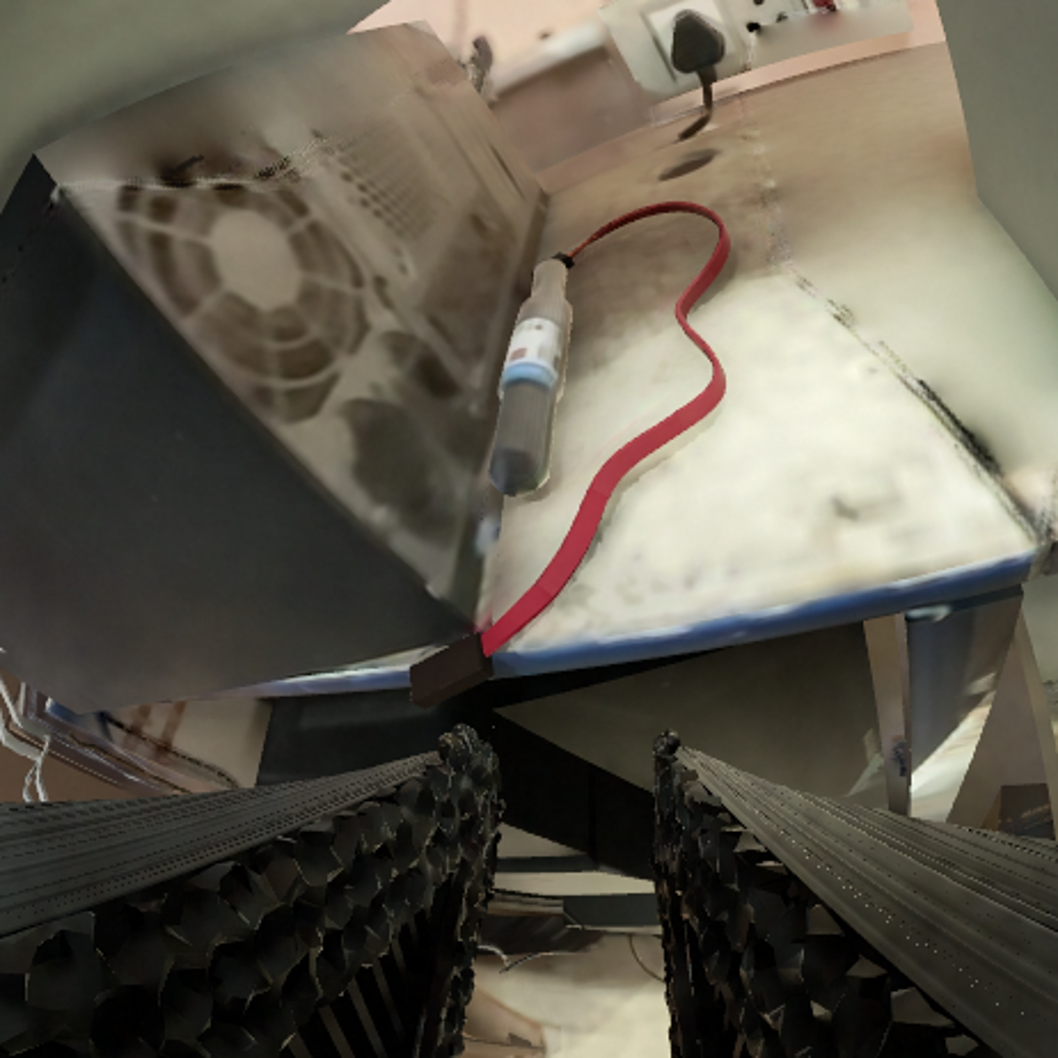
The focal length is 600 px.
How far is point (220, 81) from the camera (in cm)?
11.4
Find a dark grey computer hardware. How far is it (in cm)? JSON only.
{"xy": [227, 484], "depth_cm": 13.0}
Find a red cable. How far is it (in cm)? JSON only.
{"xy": [424, 678], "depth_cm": 17.2}
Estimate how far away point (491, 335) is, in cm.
25.0
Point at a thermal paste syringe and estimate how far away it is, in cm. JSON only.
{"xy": [518, 422], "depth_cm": 19.9}
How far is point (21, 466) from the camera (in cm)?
12.4
